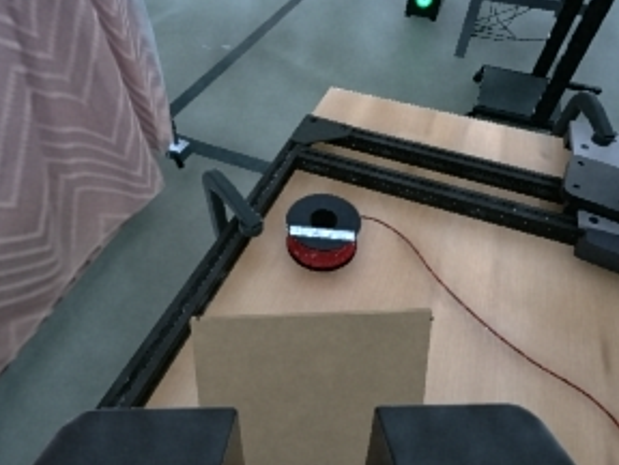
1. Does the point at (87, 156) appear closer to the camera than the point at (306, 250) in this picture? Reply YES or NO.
NO
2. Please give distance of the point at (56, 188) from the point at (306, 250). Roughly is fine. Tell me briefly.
~100 centimeters
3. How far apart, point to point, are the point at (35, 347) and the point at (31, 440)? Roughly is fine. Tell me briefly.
Just about 27 centimeters.
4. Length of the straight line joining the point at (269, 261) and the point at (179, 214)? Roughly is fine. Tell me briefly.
approx 134 centimeters
